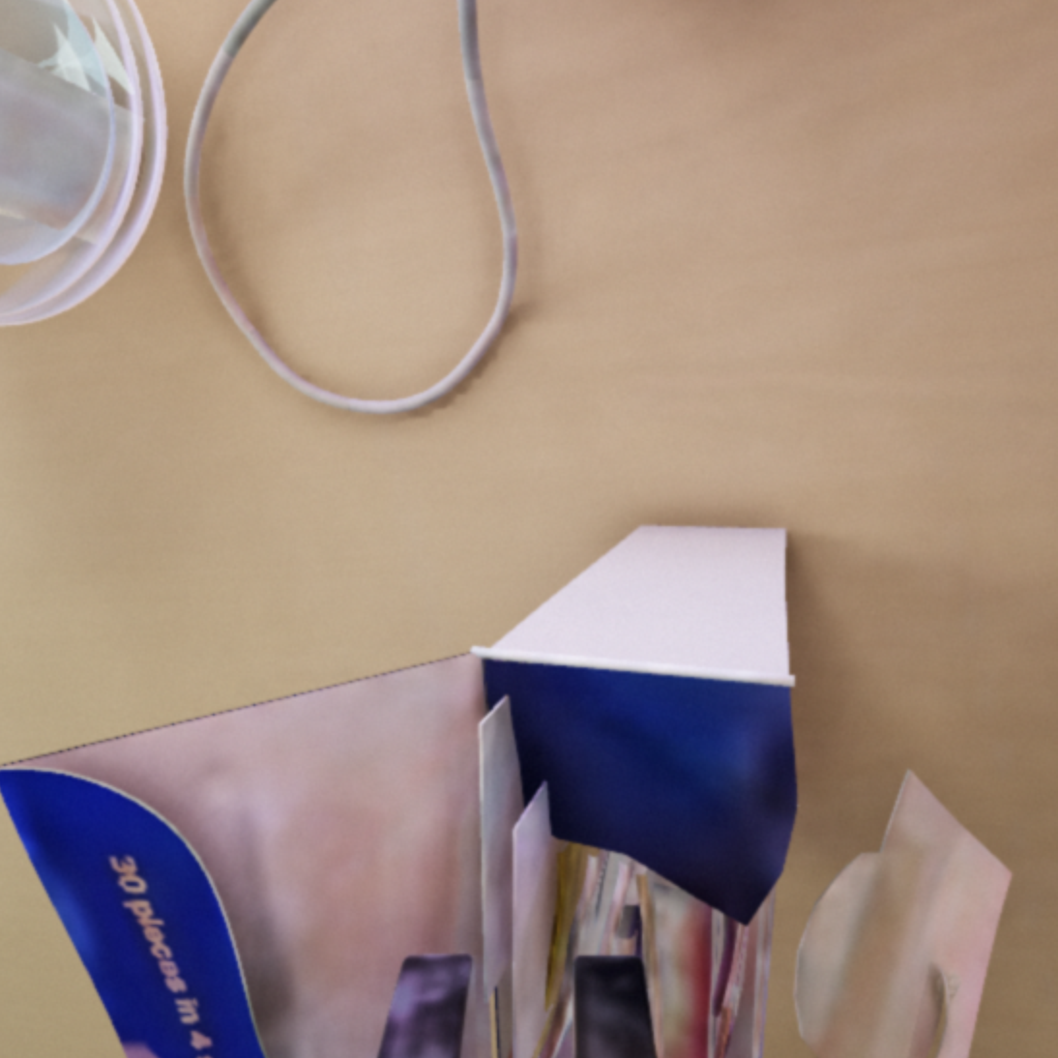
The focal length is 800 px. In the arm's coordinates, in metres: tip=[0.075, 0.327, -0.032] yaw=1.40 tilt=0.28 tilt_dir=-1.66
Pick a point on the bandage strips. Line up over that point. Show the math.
Bandage strips: pixel (532, 861)
Spot straight below the gripper: (574, 923)
Gap right in the picture: about -0.004 m
Gap up in the picture: about 0.011 m
Picture right, in the arm's axes = (cos(yaw), sin(yaw)) = (cos(1.40), sin(1.40)) = (0.170, 0.985)
Picture up, in the arm's axes = (-sin(yaw), cos(yaw)) = (-0.985, 0.170)
Move = gap right * picture right + gap up * picture up = -0.004 * (0.170, 0.985) + 0.011 * (-0.985, 0.170) = (-0.012, -0.002) m
Target = tip + move = (0.075, 0.327) + (-0.012, -0.002) = (0.063, 0.325) m
Length of the move = sqrt((-0.012)^2 + (-0.002)^2) = 0.012 m
Already lined up (within 0.02 m)? 0.012 < 0.02, so yes
